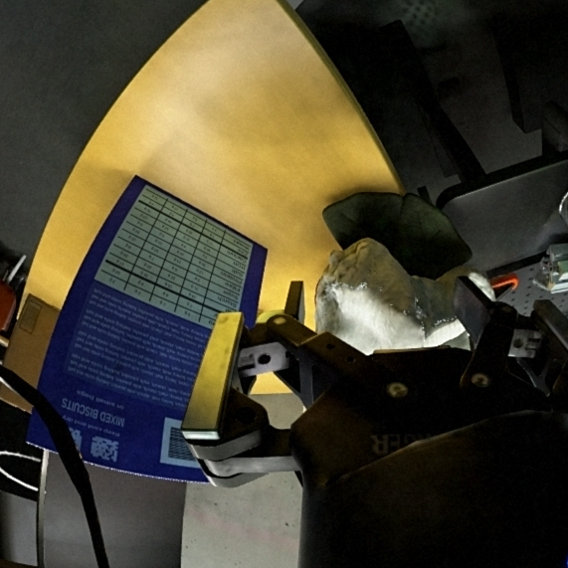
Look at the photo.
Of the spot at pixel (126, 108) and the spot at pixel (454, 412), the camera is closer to the spot at pixel (454, 412).
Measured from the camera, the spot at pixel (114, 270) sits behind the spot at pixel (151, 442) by 2.9 centimetres.
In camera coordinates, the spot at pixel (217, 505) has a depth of 96.9 centimetres.
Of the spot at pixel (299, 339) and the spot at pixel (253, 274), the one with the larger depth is the spot at pixel (253, 274).
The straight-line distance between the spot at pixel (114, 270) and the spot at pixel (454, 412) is 22.2 centimetres.
